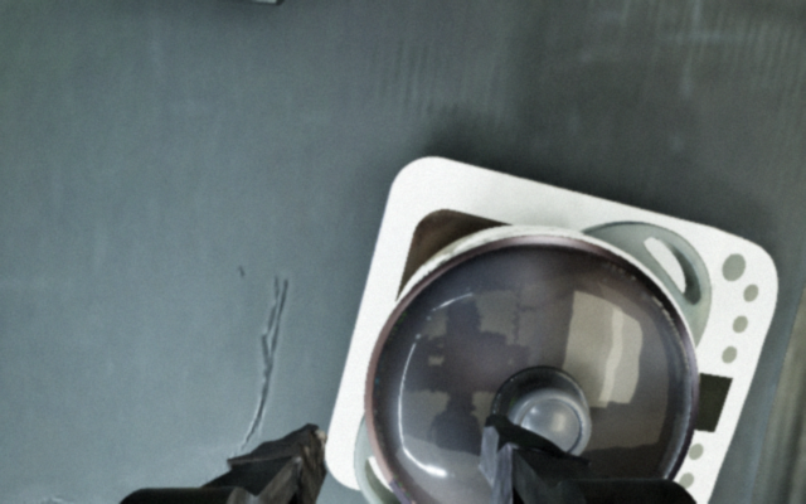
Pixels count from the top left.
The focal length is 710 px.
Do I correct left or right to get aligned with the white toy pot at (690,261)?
Hmm, right.

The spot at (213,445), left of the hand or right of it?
Left, that's it.

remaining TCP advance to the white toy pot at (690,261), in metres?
About 0.072 m along the axis.

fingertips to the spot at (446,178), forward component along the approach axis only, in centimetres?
Approx. 12.4 cm.

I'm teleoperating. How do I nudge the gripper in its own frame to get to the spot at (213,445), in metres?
It's 0.095 m to the left, 0.074 m down and 0.154 m forward.

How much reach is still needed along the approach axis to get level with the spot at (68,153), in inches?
About 6.2 in along the axis.

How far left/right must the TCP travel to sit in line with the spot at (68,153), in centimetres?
My estimate is 15.7 cm to the left.

